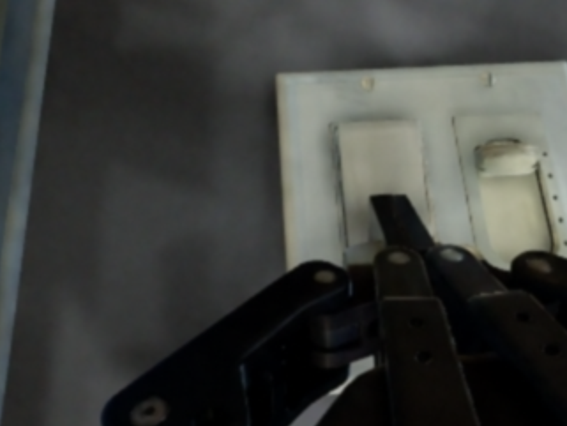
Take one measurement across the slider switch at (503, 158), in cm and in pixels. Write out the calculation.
True size: about 2.2 cm
Opposite edges: (475, 161), (540, 156)
Apparent size = sqrt((540 - 475)^2 + (161 - 156)^2) = 65 px
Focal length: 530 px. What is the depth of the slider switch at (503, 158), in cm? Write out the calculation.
Depth = focal length * true size / apparent size = 530 * 2.2 / 65 = 17.9 cm
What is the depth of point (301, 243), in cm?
17.8
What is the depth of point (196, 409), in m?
0.08
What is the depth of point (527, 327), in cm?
9.2
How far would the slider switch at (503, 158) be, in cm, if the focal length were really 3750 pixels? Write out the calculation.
Depth = focal length * true size / apparent size = 3750 * 2.2 / 65 = 126.9 cm
